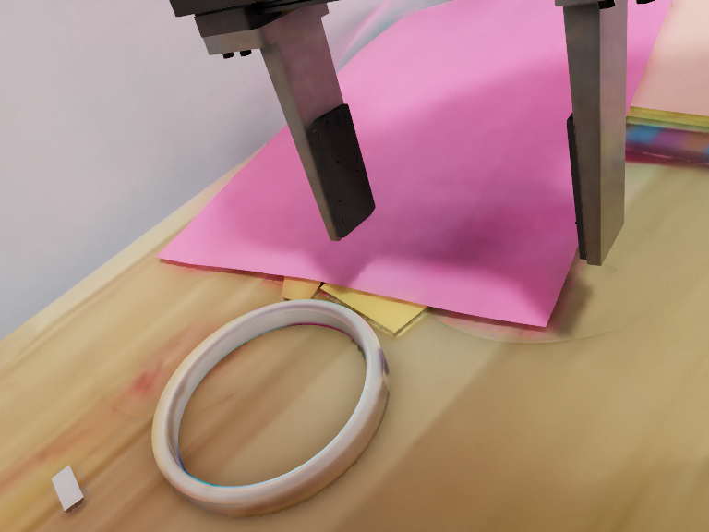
which one closer to camera, the white ring @ (x=354, y=436) or the surface at (x=377, y=187)?
=> The white ring @ (x=354, y=436) is closer.
How far from the camera would you say the surface at (x=360, y=276) is in inches? Roughly is fine.
=> 11 in.
I'm trying to tell which is farther from the camera, the surface at (x=415, y=126) or the surface at (x=661, y=86).
=> the surface at (x=415, y=126)
camera to the surface at (x=400, y=52) distance pls
Measure in inches. Roughly is fine.
=> I'd estimate 17 in.
What's the z-distance of the surface at (x=383, y=59) from the camera in inches? Roughly is fine.
=> Maybe 17 in.
Give the depth of the surface at (x=707, y=73) relative to the camera. Measure in inches. Roughly is fine.
=> 12 in, roughly.
